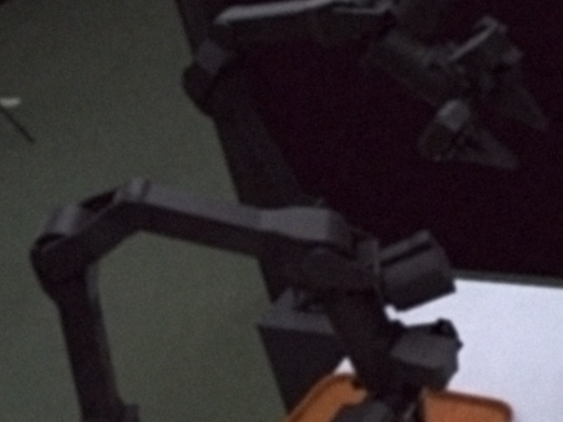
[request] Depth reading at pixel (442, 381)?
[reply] around 99.4 cm
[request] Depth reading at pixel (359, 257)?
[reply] around 101.0 cm
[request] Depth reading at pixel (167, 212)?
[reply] around 97.5 cm
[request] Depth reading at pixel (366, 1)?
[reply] around 119.3 cm
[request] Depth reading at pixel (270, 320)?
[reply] around 149.3 cm
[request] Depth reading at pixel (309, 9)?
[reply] around 122.2 cm
